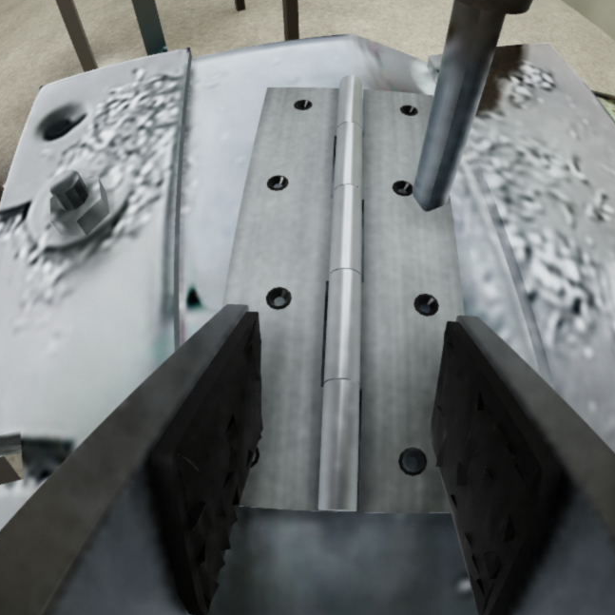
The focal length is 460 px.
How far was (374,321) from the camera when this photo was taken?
10.1cm

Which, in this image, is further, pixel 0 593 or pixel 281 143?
pixel 281 143

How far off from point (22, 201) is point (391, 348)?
0.12 meters

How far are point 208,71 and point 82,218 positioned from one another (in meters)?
0.08

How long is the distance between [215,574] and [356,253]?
75 millimetres

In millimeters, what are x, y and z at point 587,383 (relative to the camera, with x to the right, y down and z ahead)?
(64, 16, 89)

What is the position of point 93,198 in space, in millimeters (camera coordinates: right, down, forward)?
(-58, -30, 112)

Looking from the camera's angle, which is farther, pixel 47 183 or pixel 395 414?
pixel 47 183

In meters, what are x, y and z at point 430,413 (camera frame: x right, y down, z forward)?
(0.025, 0.022, 0.090)

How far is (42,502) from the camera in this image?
0.091 ft

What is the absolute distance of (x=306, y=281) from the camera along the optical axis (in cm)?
10.6

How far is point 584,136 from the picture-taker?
0.13m

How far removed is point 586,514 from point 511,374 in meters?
0.03

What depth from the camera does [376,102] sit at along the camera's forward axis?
0.14 metres

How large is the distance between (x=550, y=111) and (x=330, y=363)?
0.400ft

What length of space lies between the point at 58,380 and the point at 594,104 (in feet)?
0.65

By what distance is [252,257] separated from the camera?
0.362 feet

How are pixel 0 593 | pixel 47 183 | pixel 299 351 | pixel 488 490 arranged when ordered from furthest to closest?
1. pixel 47 183
2. pixel 299 351
3. pixel 488 490
4. pixel 0 593

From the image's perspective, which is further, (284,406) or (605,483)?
(284,406)

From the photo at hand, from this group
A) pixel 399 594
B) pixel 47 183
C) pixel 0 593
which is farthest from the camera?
pixel 47 183

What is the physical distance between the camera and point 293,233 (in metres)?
0.11

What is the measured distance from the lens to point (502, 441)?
4.4 cm

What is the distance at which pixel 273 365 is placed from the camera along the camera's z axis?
9.7cm
